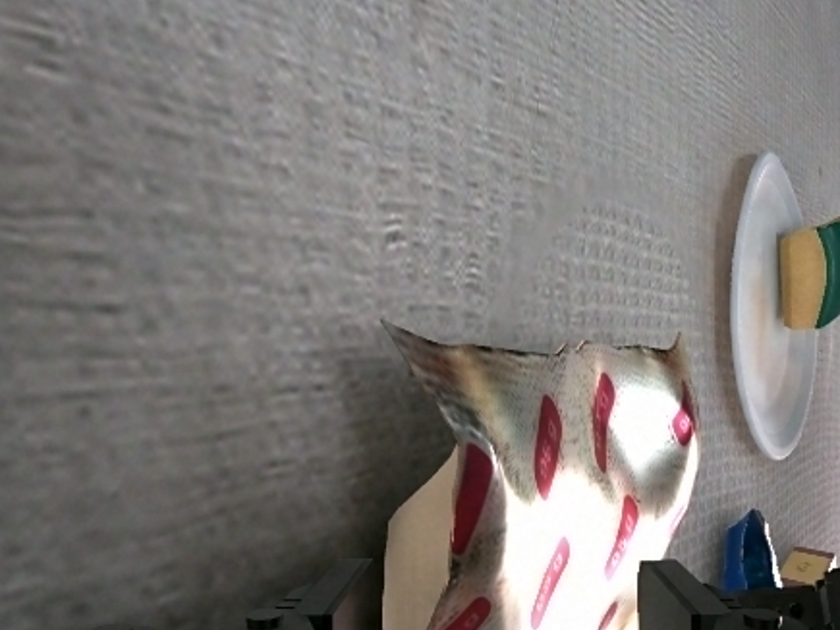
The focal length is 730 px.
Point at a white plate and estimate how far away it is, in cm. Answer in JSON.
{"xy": [775, 416], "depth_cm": 43.7}
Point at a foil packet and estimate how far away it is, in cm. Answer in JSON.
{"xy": [574, 437], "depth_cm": 17.0}
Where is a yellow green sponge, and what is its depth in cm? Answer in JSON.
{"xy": [819, 254], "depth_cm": 42.7}
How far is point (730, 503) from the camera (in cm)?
38.1
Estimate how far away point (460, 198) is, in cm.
19.7
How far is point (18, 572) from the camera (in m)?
0.108
